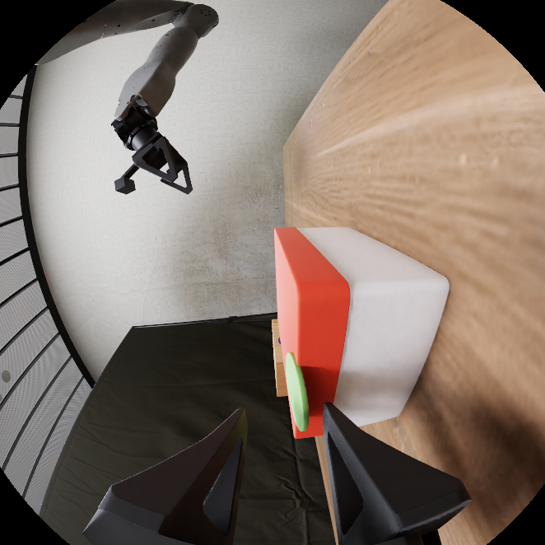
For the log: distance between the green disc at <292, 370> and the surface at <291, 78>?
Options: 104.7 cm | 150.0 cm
104.7 cm
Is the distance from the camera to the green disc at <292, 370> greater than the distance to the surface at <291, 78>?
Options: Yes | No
No
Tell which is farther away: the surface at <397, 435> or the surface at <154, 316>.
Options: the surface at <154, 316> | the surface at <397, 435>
the surface at <154, 316>
